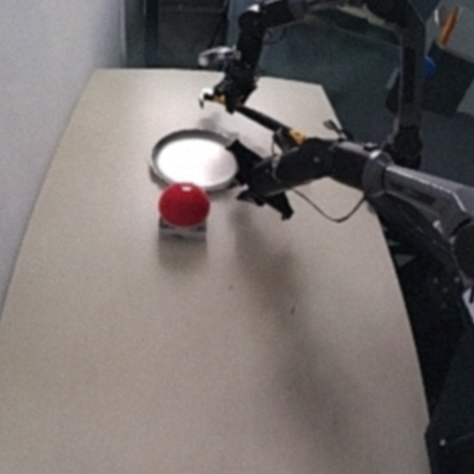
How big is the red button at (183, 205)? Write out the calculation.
Physical size ≈ 9.2 cm
Endpoints: (181, 236), (186, 182)
Size in pixels = √((186 - 181)² + (236 - 182)²) = 54 px
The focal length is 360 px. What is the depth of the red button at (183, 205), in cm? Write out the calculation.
Depth = focal length × physical size / size in pixels = 360 × 9.2 / 54 = 61.3 cm
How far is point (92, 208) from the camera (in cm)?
65.1
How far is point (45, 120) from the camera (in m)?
0.65
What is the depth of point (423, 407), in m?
0.49
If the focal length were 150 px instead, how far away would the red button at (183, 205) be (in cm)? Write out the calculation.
Depth = focal length × physical size / size in pixels = 150 × 9.2 / 54 = 25.6 cm
